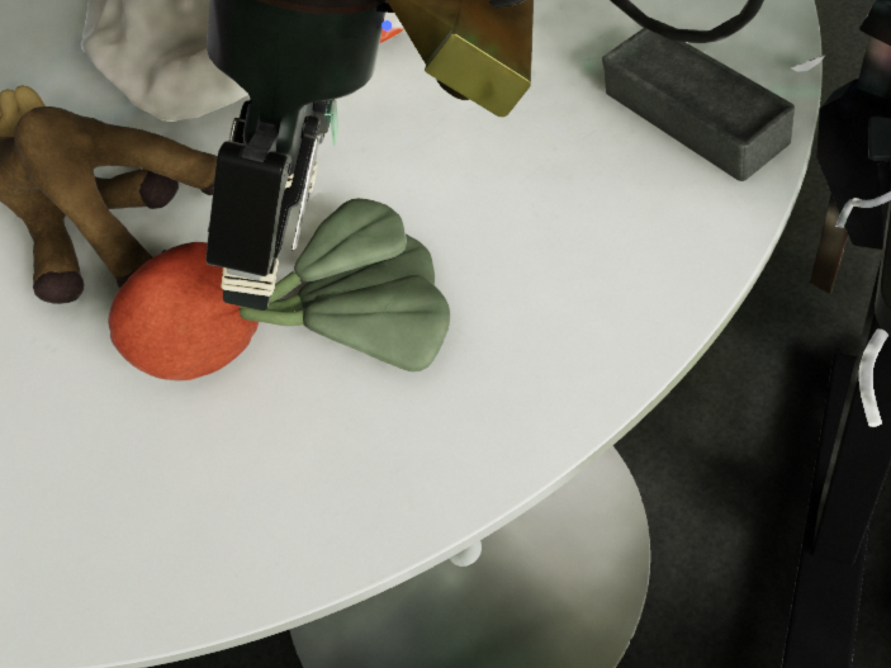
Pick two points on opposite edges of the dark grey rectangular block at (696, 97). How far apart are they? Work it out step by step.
True size ≈ 13.0 cm
Edge pixels: (617, 46), (780, 152)
Size in the image = √((780 − 617)² + (152 − 46)²) = 194 px
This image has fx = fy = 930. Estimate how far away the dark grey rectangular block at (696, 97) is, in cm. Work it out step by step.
Distance from the camera = focal length × true size / size in the image = 930 × 13.0 / 194 = 62.3 cm
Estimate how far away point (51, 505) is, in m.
0.498
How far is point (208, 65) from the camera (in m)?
0.620
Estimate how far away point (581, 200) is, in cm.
58.1
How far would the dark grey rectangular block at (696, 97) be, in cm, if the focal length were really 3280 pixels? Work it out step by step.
Distance from the camera = focal length × true size / size in the image = 3280 × 13.0 / 194 = 219.8 cm
